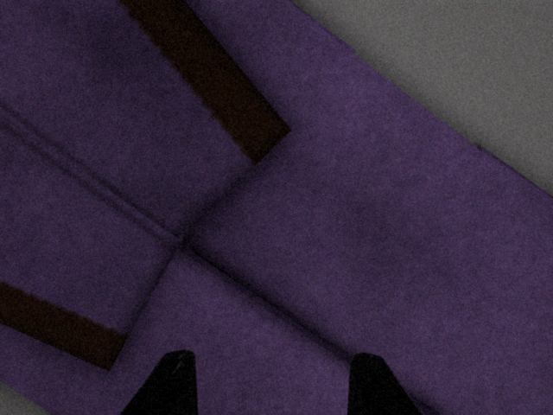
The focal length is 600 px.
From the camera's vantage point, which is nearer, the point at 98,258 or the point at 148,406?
the point at 148,406

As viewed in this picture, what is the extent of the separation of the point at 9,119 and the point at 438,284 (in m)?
0.145

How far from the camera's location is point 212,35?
0.176m

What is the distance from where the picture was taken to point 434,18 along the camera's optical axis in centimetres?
18.4

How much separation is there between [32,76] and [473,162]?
13.7 cm

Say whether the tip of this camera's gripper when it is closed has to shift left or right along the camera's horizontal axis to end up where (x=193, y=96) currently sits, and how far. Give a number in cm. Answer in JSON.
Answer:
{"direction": "left", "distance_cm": 2.4}

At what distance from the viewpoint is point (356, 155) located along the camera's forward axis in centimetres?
18.5

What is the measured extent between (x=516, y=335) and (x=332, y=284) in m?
0.063

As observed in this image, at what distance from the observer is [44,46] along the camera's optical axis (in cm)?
17.7

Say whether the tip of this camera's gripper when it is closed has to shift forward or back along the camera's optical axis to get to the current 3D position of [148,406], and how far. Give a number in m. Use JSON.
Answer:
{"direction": "back", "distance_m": 0.026}

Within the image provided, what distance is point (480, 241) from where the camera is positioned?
0.189 m

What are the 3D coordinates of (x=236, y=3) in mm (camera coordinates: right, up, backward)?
(-12, 61, -177)

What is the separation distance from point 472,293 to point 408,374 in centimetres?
3.5

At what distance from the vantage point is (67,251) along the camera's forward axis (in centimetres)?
19.0

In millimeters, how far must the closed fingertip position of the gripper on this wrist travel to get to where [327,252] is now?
78

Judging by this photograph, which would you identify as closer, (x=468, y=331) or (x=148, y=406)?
(x=148, y=406)

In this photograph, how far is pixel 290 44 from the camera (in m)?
0.178

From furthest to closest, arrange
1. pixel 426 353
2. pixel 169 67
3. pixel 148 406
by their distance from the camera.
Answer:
1. pixel 426 353
2. pixel 169 67
3. pixel 148 406

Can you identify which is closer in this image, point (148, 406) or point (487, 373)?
point (148, 406)

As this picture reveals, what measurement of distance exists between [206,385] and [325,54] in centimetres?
11.5

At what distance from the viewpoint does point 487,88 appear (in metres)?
0.188

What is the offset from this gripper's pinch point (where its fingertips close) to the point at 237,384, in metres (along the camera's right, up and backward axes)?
(-0.013, -0.024, -0.081)

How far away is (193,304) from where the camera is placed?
19.4cm

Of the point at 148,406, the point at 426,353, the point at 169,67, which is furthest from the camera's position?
the point at 426,353

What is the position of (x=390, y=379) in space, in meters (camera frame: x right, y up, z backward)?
(0.020, -0.030, -0.103)

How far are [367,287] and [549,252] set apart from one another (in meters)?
0.058

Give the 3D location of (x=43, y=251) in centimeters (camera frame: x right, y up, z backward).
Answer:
(-7.5, -1.4, -19.0)
